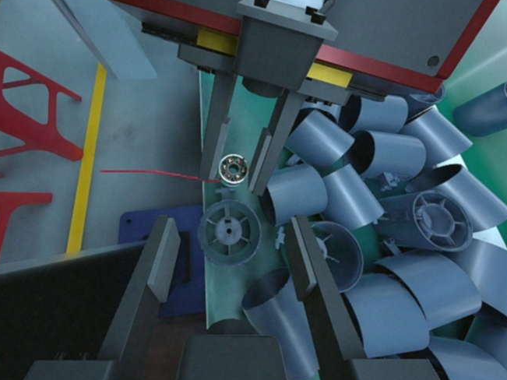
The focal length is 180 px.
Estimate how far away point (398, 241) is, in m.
0.19
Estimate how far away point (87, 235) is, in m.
0.82
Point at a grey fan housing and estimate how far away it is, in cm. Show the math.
Pixel: (401, 156)
Edge pixels: (380, 189), (387, 133)
Apparent size = sqrt((387 - 380)**2 + (189 - 133)**2) = 56 px
Physical size ~ 6.1 cm
Distance from the camera = focal length * physical size / apparent size = 180 * 6.1 / 56 = 19.6 cm
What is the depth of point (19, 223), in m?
0.82
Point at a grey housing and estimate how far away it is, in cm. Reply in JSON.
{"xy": [223, 237], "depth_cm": 18.1}
